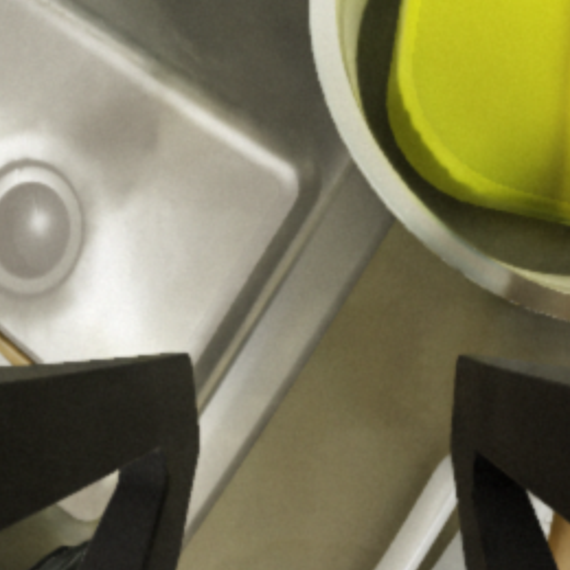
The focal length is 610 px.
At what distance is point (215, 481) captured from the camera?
17.2cm

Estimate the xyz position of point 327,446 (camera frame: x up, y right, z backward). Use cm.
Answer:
(-4.6, 1.2, -17.0)

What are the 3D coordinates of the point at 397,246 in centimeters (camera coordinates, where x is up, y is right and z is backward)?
(1.1, 3.2, -16.9)

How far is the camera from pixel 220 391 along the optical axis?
0.564 ft

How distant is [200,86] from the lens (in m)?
0.35

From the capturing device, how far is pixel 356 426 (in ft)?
0.56

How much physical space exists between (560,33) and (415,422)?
11.1 centimetres

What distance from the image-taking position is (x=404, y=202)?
4.28 inches

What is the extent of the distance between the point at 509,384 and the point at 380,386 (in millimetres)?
121

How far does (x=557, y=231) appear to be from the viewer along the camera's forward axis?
0.14 m

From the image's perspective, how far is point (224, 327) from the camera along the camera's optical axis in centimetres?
35.5

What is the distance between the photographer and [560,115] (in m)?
0.12

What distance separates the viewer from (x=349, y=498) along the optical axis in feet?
0.56

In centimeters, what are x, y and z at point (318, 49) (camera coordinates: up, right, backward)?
(4.5, 0.6, -11.0)

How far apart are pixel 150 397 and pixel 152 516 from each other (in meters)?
0.01
